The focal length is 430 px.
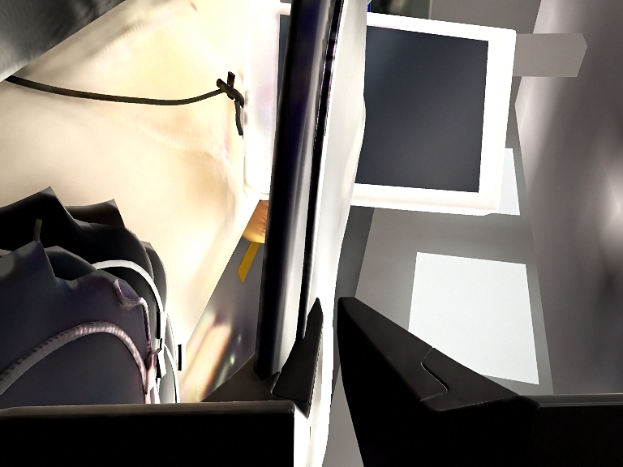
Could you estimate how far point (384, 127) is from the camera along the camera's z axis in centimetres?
40.7

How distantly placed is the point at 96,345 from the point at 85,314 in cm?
2.2

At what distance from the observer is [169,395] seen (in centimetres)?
41.8

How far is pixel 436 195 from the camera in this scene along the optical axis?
420 millimetres

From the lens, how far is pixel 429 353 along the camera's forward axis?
0.073 m

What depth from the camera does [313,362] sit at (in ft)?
0.227

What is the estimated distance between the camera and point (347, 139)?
0.481ft

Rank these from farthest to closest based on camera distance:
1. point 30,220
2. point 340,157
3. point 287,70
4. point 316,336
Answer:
point 30,220, point 340,157, point 316,336, point 287,70

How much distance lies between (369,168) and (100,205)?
0.766 ft

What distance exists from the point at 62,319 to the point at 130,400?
0.290 ft

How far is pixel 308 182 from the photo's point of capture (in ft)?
0.220

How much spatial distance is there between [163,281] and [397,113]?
261 mm

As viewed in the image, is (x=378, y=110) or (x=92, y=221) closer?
(x=92, y=221)

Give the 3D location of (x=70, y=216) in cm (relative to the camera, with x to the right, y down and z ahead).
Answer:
(-14.9, -1.1, 26.6)

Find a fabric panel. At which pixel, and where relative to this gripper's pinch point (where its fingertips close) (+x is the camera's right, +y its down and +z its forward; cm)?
(313, 242), offset (-0.3, -2.0, -3.8)

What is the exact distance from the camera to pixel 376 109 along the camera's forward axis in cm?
40.5

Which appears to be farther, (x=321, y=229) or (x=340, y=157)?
(x=340, y=157)

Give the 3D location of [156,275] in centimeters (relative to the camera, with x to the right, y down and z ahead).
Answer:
(-12.6, 3.4, 34.9)
